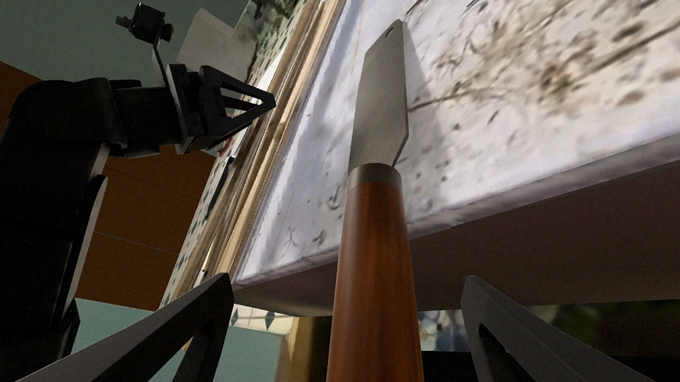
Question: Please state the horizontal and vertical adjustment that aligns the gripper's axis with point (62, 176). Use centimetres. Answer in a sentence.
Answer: To center point (62, 176) on the tool axis, the gripper moves 22.2 cm to the left and 2.1 cm down.

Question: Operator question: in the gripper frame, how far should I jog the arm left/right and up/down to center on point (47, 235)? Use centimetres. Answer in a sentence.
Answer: Aligning the claw with point (47, 235) in the gripper frame takes 24.4 cm to the left and 6.8 cm down.

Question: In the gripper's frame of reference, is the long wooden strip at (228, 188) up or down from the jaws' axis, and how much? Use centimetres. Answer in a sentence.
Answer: The gripper's vertical error to the long wooden strip at (228, 188), expressed in its own frame, is 6.4 cm down.

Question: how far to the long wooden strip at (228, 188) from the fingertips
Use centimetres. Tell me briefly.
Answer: Roughly 24.6 cm.

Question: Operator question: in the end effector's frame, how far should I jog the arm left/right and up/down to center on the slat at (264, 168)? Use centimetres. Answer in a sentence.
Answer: Shift 10.9 cm to the left and 7.6 cm down.

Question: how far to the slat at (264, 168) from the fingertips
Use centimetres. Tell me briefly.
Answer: Roughly 31.6 cm.

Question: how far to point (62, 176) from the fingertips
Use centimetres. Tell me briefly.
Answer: Roughly 26.0 cm.

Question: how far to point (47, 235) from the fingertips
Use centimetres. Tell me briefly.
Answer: Roughly 28.1 cm.

